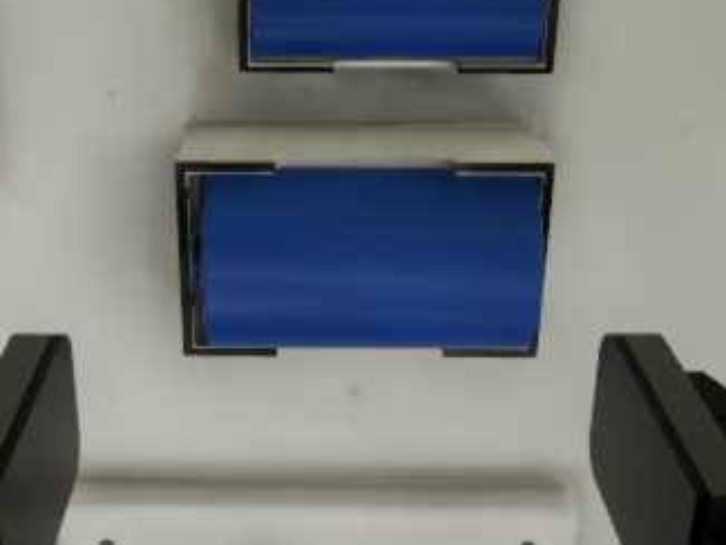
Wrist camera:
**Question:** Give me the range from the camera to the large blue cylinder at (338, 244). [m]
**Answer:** Around 0.189 m.

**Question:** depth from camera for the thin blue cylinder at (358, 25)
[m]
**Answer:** It's roughly 0.188 m from the lens.

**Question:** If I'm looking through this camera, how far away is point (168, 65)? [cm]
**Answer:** I'd say 20.5 cm.

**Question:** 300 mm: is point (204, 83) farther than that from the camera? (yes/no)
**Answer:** No

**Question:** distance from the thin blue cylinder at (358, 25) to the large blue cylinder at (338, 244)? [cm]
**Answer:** Close to 3.7 cm.

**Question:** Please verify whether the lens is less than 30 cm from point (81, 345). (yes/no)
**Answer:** Yes

